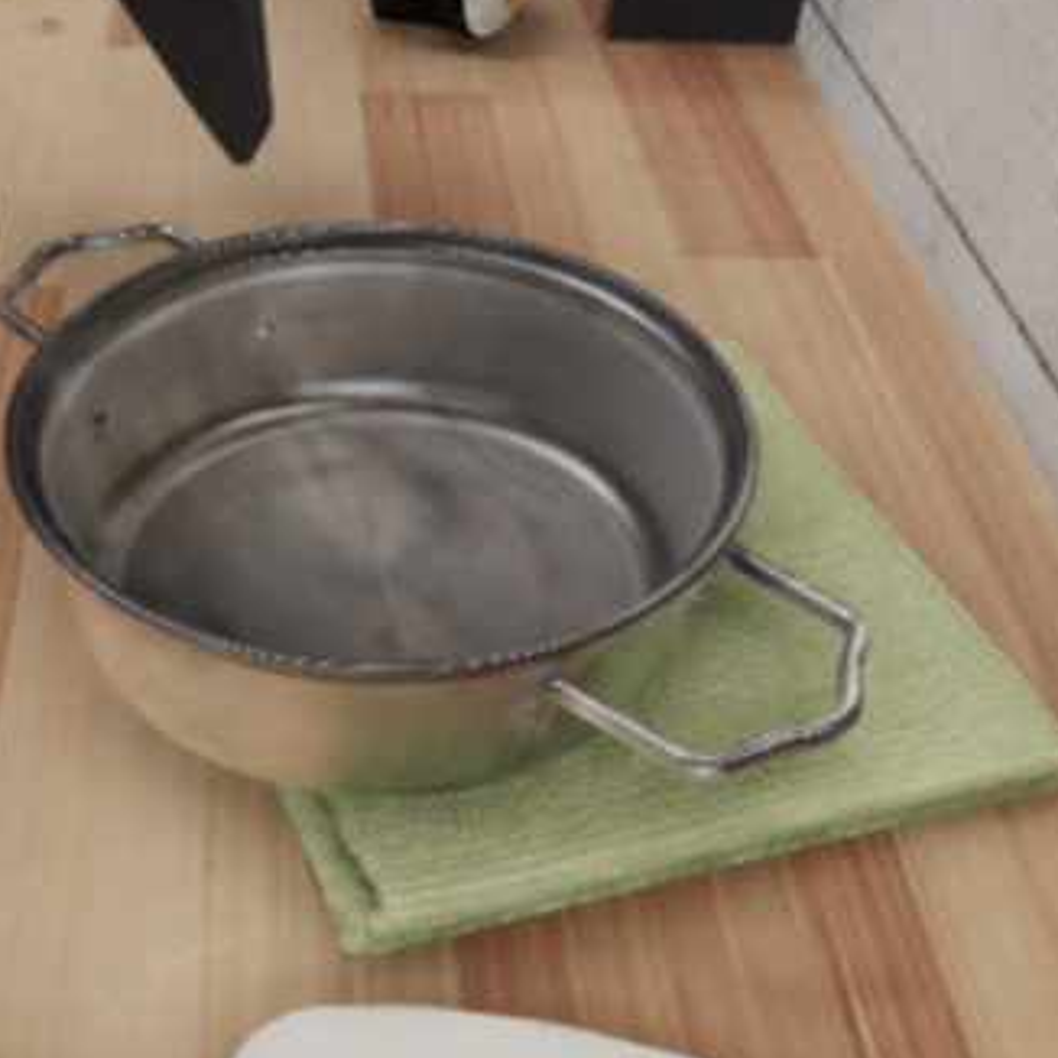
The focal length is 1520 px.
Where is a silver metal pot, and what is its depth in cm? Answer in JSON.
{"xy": [394, 462], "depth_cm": 24.2}
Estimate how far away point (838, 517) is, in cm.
23.9
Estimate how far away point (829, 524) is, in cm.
23.7
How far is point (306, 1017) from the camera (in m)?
0.17
